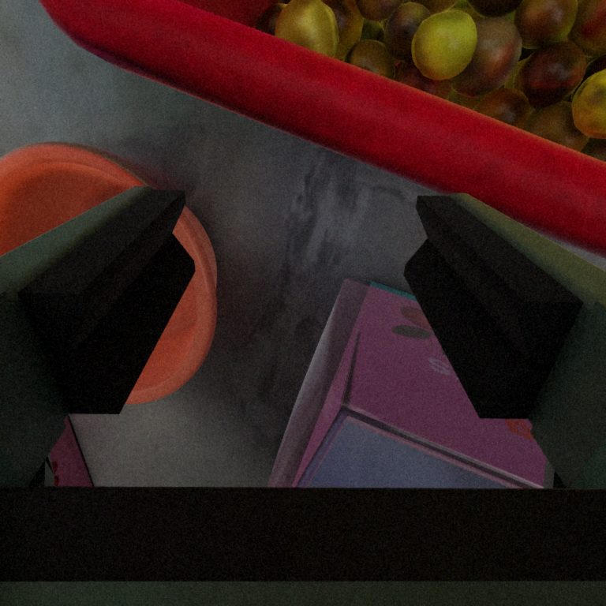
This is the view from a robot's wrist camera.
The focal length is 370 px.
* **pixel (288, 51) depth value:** 11.6cm.
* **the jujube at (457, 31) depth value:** 17.9cm.
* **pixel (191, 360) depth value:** 38.4cm.
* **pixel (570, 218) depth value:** 11.3cm.
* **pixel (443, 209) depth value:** 7.9cm.
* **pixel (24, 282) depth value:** 4.7cm.
